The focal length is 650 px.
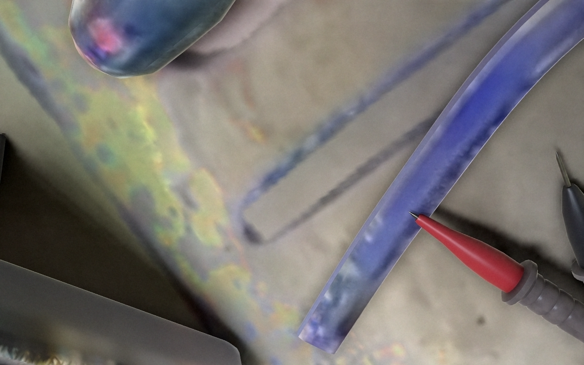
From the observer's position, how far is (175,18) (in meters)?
0.153

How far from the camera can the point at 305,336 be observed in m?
0.213

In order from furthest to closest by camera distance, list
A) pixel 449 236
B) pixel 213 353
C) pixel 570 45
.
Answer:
pixel 213 353 > pixel 449 236 > pixel 570 45

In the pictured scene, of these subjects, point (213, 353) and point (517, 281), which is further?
point (213, 353)

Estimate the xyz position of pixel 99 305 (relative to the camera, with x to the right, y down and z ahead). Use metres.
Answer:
(-0.054, 0.035, 0.182)

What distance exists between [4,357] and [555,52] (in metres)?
0.154

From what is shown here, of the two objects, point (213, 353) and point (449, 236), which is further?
point (213, 353)

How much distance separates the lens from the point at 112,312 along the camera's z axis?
184 mm

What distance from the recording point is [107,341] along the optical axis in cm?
17.6

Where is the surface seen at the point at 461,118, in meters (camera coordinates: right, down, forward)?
(0.046, -0.017, 0.176)

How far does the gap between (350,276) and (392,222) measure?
0.076ft

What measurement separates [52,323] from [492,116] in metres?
0.127

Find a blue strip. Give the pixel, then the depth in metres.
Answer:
(455, 125), 0.177 metres

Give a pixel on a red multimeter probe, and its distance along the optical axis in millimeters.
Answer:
[502,273], 183 millimeters

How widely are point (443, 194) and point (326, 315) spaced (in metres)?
0.056

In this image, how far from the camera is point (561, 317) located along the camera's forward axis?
7.17 inches

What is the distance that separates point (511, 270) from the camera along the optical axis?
18.3cm

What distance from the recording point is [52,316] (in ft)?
0.545

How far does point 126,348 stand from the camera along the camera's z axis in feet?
0.592
